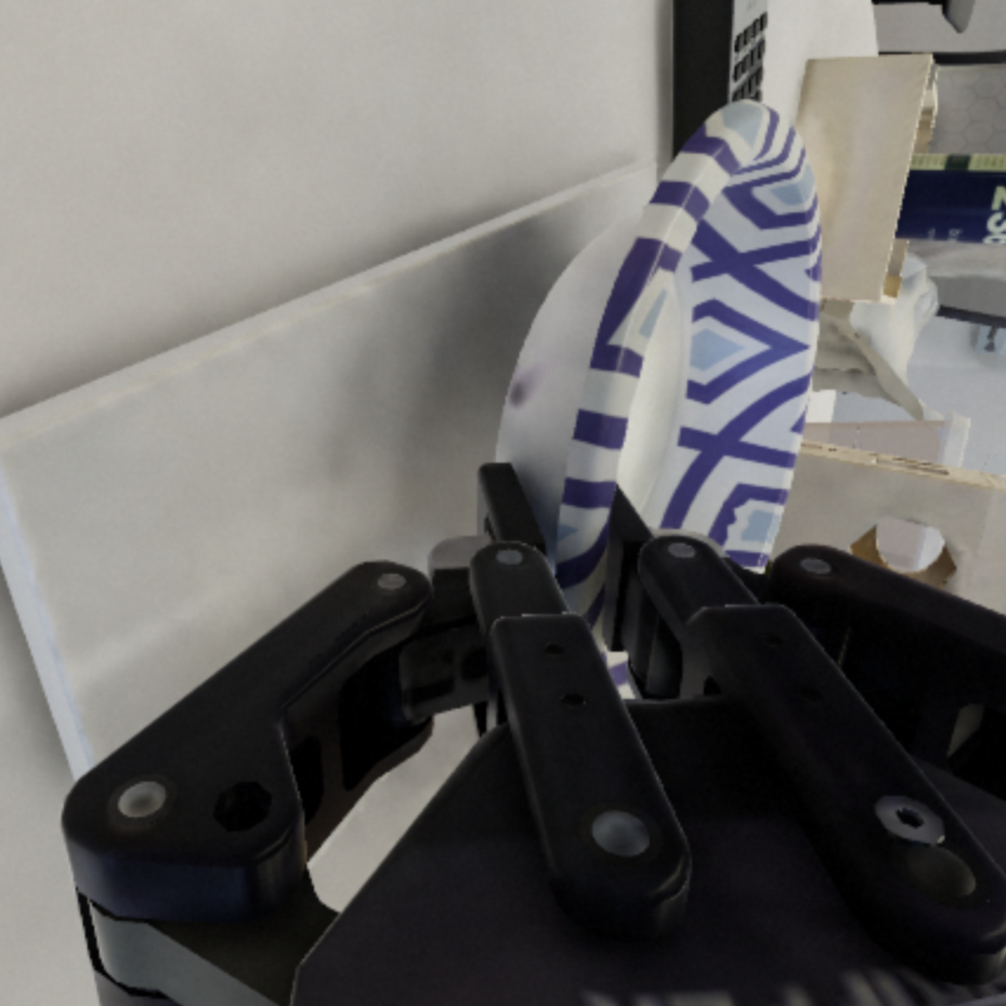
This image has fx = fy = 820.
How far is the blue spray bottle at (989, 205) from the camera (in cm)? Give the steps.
Real size ≈ 5.1 cm
Edge pixels: (988, 245), (991, 153)
Apparent size = √((991 - 988)² + (245 - 153)²) = 92 px
Depth = focal length × real size / apparent size = 820 × 5.1 / 92 = 45.5 cm
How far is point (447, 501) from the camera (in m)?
0.192
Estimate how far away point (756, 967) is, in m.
0.065
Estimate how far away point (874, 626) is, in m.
0.112
